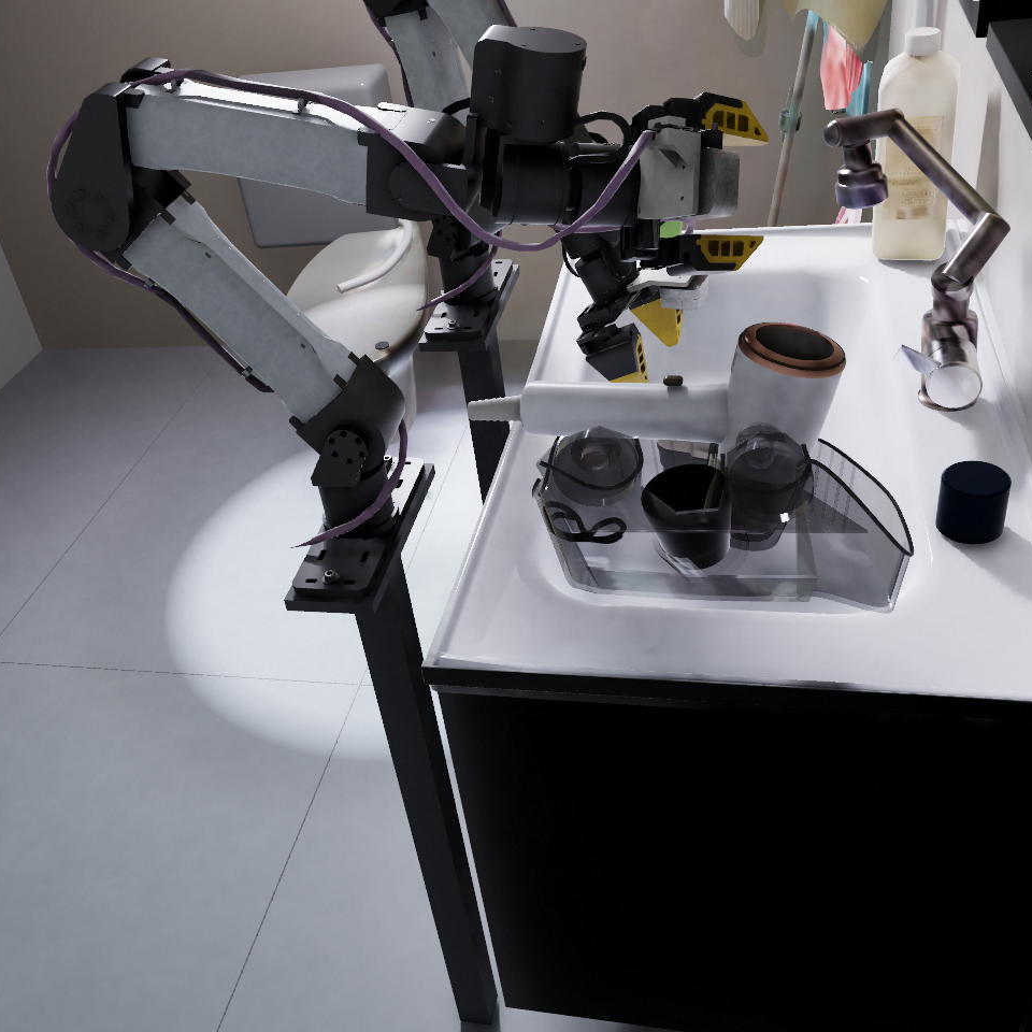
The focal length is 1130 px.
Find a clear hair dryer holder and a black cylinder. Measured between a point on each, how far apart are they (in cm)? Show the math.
Clear hair dryer holder: at (785, 546), depth ~ 83.9 cm
Black cylinder: at (962, 500), depth ~ 89.8 cm
Difference across the image ~ 16.1 cm
Depth difference = 89.8 - 83.9 = 5.9 cm
Distance = sqrt(difference across the image**2 + depth difference**2) = sqrt(16.1**2 + 5.9**2) = 17.1 cm
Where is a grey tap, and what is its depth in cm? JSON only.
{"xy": [939, 362], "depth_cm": 100.9}
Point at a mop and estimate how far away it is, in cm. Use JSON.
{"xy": [792, 120], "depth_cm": 218.7}
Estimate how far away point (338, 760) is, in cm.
189.1
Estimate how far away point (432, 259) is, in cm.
293.8
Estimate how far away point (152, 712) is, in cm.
205.0
